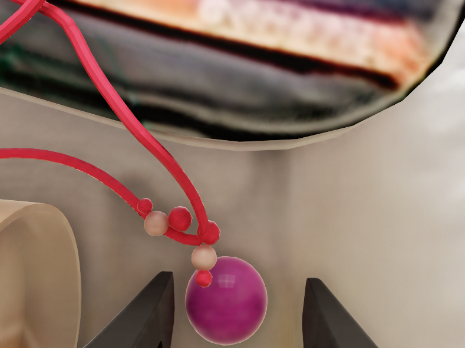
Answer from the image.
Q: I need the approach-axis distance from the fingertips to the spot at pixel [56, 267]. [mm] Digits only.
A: 7
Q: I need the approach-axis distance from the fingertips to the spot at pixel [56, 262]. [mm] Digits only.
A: 7
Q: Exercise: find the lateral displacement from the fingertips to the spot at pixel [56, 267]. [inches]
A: left 1.8
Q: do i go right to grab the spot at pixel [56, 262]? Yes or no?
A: no
